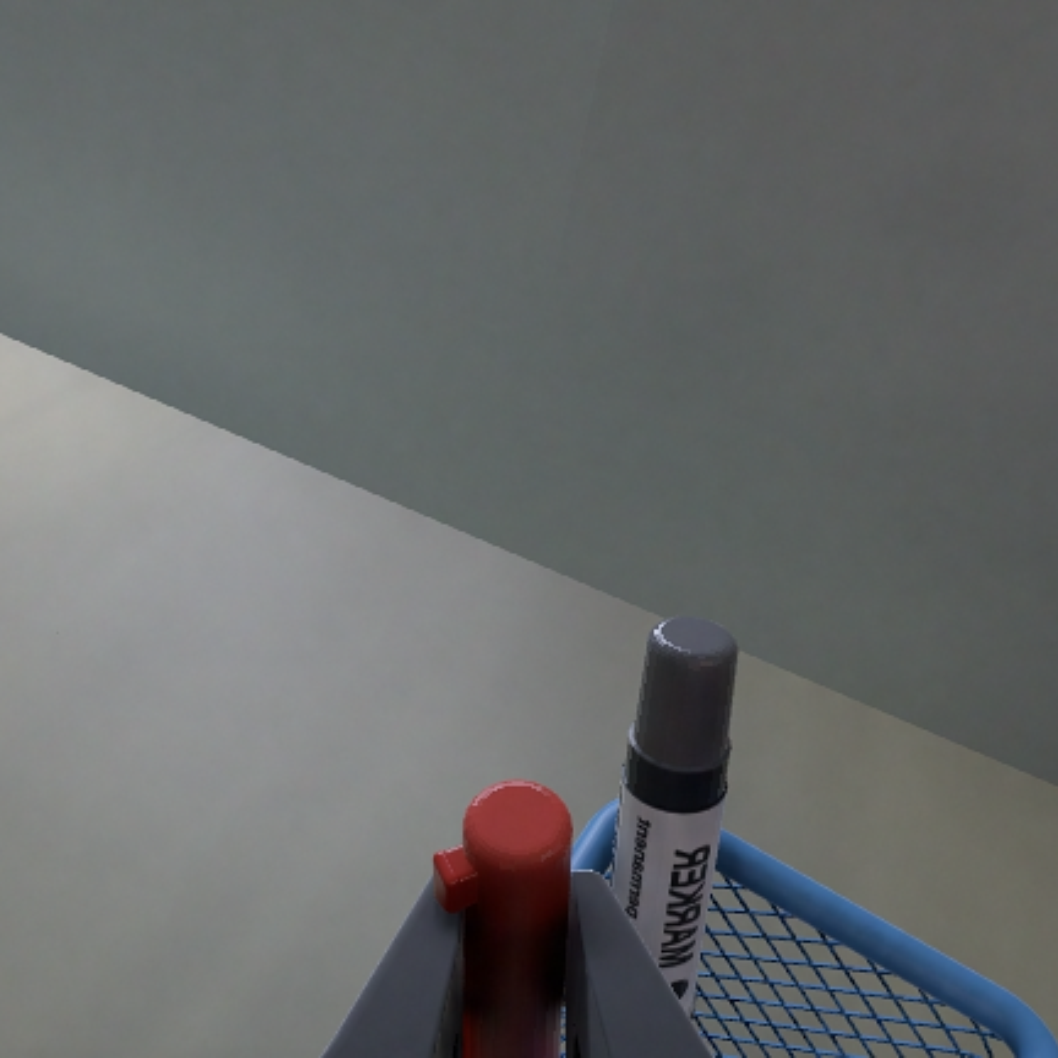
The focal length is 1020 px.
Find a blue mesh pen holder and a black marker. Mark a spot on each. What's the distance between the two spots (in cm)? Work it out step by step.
Blue mesh pen holder: at (860, 939), depth ~ 15.9 cm
Black marker: at (662, 826), depth ~ 14.9 cm
Offset in the image plane ~ 3.8 cm
Depth offset = 15.9 - 14.9 = 1.0 cm
Distance = sqrt(offset in the image plane**2 + depth offset**2) = sqrt(3.8**2 + 1.0**2) = 3.9 cm
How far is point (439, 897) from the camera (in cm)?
9.3
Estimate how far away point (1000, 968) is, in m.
0.274
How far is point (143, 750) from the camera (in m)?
0.278
